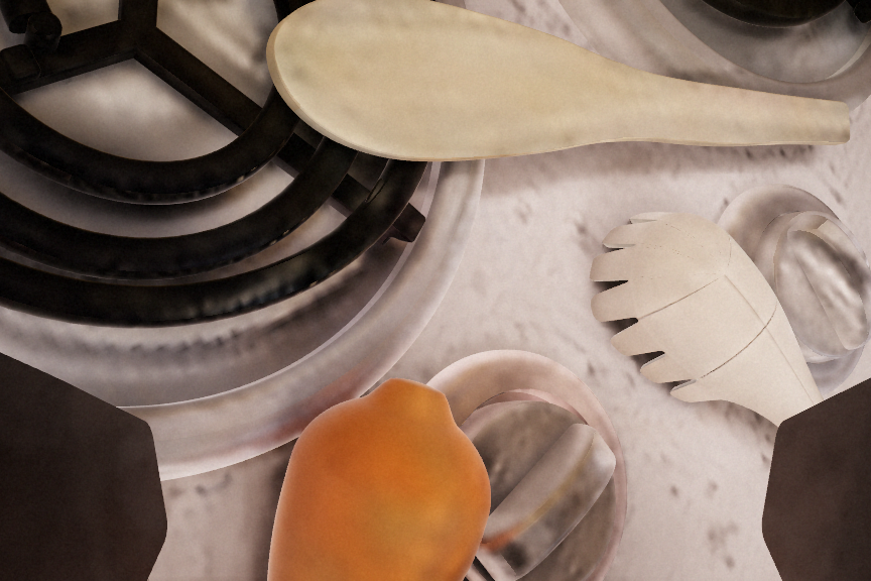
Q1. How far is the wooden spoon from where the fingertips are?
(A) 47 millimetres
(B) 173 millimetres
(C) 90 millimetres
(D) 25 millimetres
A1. C

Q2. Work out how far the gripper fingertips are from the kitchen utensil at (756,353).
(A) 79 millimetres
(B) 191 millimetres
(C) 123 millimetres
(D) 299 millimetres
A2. C

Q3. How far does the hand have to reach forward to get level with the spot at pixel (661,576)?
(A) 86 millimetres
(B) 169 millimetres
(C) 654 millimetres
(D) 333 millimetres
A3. A

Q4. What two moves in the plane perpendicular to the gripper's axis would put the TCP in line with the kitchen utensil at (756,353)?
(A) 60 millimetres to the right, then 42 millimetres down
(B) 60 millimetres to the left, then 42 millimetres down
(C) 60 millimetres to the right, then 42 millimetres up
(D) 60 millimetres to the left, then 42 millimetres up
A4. A

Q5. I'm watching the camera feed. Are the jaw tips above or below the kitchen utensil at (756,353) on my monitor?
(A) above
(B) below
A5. B

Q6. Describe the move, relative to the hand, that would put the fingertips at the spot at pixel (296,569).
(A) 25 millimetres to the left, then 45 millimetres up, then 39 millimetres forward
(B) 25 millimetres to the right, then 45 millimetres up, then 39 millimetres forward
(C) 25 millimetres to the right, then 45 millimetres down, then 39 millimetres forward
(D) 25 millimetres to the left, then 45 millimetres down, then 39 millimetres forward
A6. D

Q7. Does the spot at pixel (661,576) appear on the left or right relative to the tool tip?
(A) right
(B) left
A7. A

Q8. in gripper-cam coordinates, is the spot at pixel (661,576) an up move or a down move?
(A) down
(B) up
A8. A

